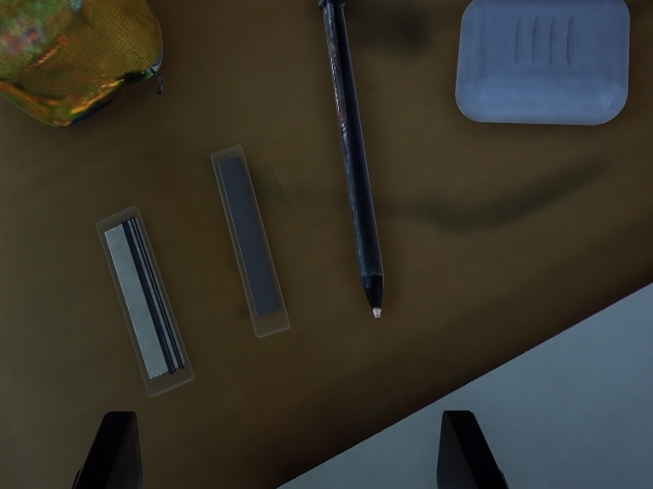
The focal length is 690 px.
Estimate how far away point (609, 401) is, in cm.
18.8
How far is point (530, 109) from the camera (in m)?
0.214
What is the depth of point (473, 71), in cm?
21.7
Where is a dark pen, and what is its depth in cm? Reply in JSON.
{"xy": [343, 67], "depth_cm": 24.2}
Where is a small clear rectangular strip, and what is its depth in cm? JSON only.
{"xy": [141, 275], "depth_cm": 24.2}
